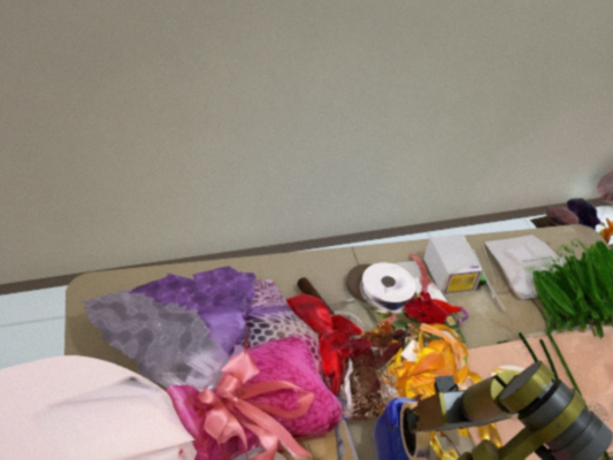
Depth order question: does the ribbon spool at x=370, y=276 come after the grey patterned wrapping at x=190, y=328 going away from the camera?
yes
Could you work out the distance between the grey patterned wrapping at x=190, y=328 and the red satin bow at x=330, y=342? Answer in feet. Roughly is fine. Tell me briefly.
I'd say 1 ft.
I'm trying to tell which is farther from the camera, pixel x=507, y=252 or pixel x=566, y=419. Tell me briefly.
Looks like pixel x=507, y=252.
